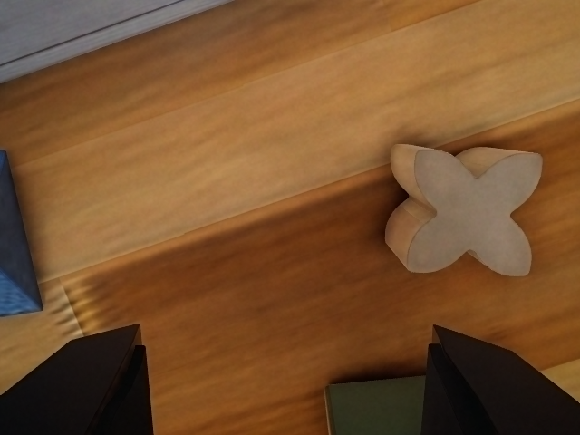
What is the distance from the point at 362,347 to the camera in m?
0.139

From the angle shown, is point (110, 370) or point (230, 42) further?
point (230, 42)

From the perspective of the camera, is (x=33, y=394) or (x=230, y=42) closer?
(x=33, y=394)

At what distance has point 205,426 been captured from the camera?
0.467 feet

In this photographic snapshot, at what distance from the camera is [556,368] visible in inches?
5.50

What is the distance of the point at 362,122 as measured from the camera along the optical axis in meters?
0.130

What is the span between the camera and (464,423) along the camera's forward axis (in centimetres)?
6.2

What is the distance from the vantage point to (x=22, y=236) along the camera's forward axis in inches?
5.19

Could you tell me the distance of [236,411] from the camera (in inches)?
5.57

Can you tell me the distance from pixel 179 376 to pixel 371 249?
0.057m

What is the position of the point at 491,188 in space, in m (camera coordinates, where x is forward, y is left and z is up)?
(0.106, -0.038, 0.006)

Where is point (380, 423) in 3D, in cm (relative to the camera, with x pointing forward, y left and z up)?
(11.8, -1.9, -4.3)

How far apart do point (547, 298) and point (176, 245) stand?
9.1cm

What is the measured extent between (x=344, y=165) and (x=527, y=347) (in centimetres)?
6.4

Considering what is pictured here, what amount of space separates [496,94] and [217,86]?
64 millimetres

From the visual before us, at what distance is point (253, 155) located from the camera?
0.131 metres

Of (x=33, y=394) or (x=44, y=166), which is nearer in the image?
(x=33, y=394)
